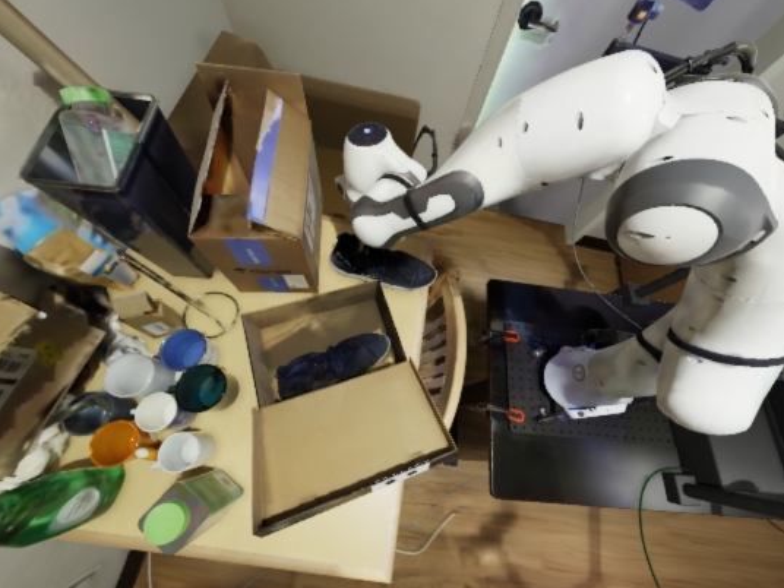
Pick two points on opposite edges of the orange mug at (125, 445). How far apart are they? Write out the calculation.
Physical size ≈ 9.3 cm
Endpoints: (121, 419), (128, 463)
Size in pixels = √((128 − 121)² + (463 − 419)²) = 45 px
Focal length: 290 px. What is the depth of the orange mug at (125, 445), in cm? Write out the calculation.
Distance = focal length × physical size ÷ size in pixels = 290 × 9.3 ÷ 45 = 59.9 cm
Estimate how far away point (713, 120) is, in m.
0.25
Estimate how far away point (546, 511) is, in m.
1.42
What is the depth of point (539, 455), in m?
0.74
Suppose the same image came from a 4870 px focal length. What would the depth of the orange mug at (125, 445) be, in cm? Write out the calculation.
Distance = focal length × physical size ÷ size in pixels = 4870 × 9.3 ÷ 45 = 1006.5 cm
